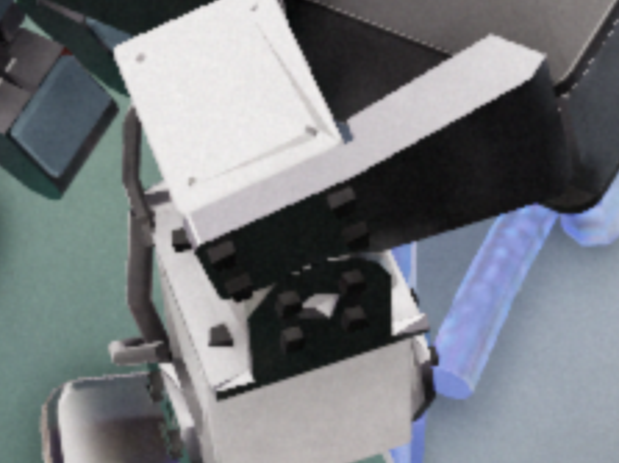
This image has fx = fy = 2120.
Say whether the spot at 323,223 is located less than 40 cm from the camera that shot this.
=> yes
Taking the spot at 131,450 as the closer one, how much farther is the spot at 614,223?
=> ~103.4 cm
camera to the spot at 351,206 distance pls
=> ~26.8 cm
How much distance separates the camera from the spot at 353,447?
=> ~34.1 cm
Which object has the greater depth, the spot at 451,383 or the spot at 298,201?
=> the spot at 451,383
